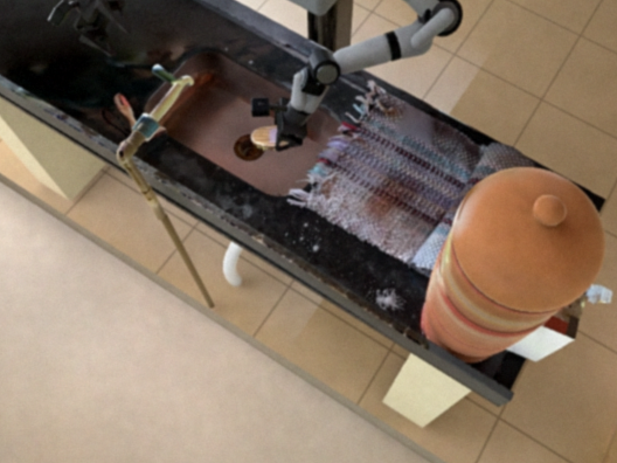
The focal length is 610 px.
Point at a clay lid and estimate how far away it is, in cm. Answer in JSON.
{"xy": [557, 244], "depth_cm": 87.6}
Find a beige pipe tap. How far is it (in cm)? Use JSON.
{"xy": [146, 125], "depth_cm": 126.1}
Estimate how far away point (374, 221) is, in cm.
148.8
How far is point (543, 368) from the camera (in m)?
2.180
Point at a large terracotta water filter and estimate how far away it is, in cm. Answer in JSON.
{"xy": [459, 319], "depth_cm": 107.3}
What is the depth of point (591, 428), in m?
2.104
